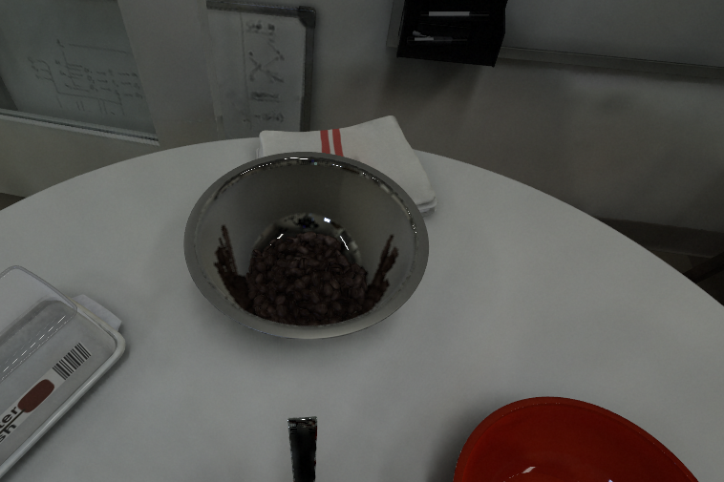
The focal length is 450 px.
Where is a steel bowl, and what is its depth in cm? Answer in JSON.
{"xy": [305, 187], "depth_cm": 43.8}
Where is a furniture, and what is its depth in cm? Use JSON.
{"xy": [696, 275], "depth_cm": 121.8}
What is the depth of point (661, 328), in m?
0.408
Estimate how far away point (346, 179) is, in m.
0.424
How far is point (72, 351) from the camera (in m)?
0.334
